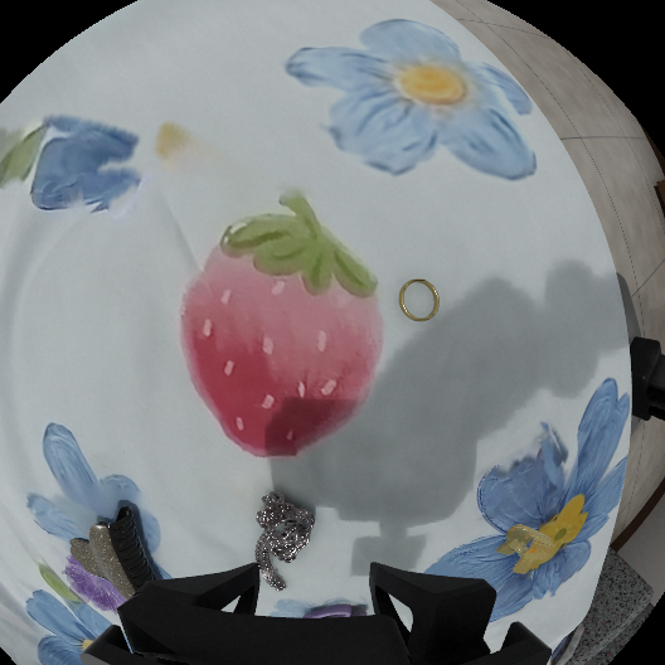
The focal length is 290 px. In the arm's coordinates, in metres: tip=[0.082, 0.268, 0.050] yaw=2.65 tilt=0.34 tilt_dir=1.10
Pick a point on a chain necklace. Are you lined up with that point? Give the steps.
Chain necklace: at (302, 534)
Where the gripper would land: (313, 527)
Error right in the picture ≈ -0.007 m
Error up in the picture ≈ 0.000 m
Picture right, in the arm's axes = (cos(yaw), sin(yaw)) = (cos(2.65), sin(2.65)) = (-0.882, 0.472)
Picture up, in the arm's axes = (-sin(yaw), cos(yaw)) = (-0.472, -0.882)
Move = error right × picture right + error up × picture up = -0.007 × (-0.882, 0.472) + 0.000 × (-0.472, -0.882) = (0.006, -0.003) m
New position = tip + move = (0.082, 0.268) + (0.006, -0.003) = (0.088, 0.265) m
Length of the move = √(0.006² + (-0.003)²) = 0.007 m
Lined up (within 0.02 m)? 0.007 < 0.02, so yes
